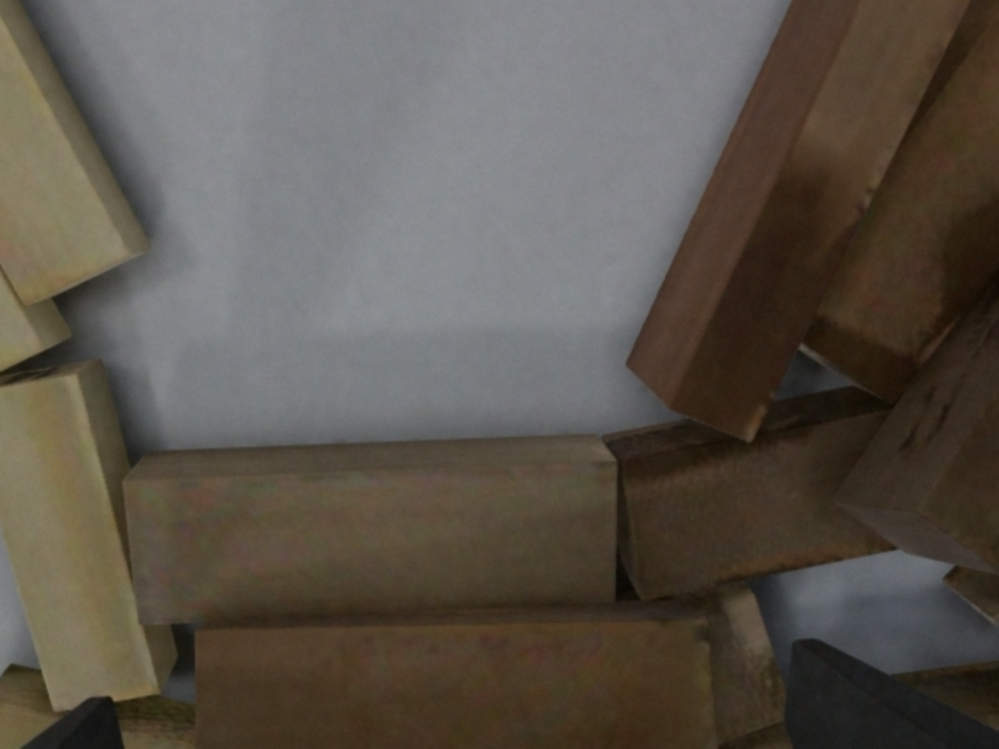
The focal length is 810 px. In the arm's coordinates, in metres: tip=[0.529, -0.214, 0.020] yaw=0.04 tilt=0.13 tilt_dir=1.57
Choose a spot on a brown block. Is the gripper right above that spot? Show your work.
Brown block: at (294, 499)
Where the gripper would land: (452, 685)
Error right in the image ≈ -0.021 m
Error up in the image ≈ 0.024 m
Image right, in the arm's axes = (cos(yaw), sin(yaw)) = (cos(0.04), sin(0.04)) = (0.999, 0.040)
Image up, in the arm's axes = (-sin(yaw), cos(yaw)) = (-0.040, 0.999)
Move = error right · image right + error up · image up = -0.021 · (0.999, 0.040) + 0.024 · (-0.040, 0.999) = (-0.022, 0.023) m
Goal = tip + move = (0.529, -0.214) + (-0.022, 0.023) = (0.507, -0.191) m
Length of the move = √((-0.022)² + 0.023²) = 0.032 m
Lined up (within 0.02 m)? 0.032 ≥ 0.02, so no
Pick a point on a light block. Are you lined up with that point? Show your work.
Light block: at (9, 83)
Where the gripper would land: (452, 685)
Error right in the image ≈ -0.053 m
Error up in the image ≈ 0.082 m
Image right, in the arm's axes = (cos(yaw), sin(yaw)) = (cos(0.04), sin(0.04)) = (0.999, 0.040)
Image up, in the arm's axes = (-sin(yaw), cos(yaw)) = (-0.040, 0.999)
Move = error right · image right + error up · image up = -0.053 · (0.999, 0.040) + 0.082 · (-0.040, 0.999) = (-0.056, 0.080) m
Goal = tip + move = (0.529, -0.214) + (-0.056, 0.080) = (0.473, -0.134) m
Length of the move = √((-0.056)² + 0.080²) = 0.098 m
Lined up (within 0.02 m)? 0.098 ≥ 0.02, so no
